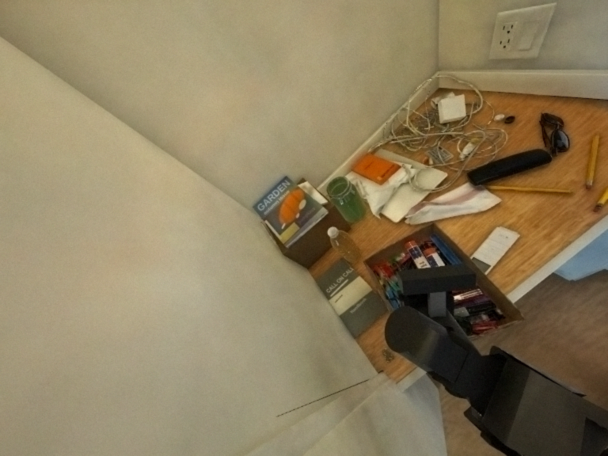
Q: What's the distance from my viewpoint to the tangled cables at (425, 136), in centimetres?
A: 64.0 cm
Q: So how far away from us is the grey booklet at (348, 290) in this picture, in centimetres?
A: 57.8 cm
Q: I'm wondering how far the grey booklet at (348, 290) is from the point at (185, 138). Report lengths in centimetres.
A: 62.6 cm
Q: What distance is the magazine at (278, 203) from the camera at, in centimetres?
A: 64.8 cm
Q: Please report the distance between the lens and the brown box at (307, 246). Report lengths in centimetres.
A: 61.7 cm
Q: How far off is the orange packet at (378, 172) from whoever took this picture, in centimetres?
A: 69.1 cm
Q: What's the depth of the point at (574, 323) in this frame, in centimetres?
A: 77.7 cm
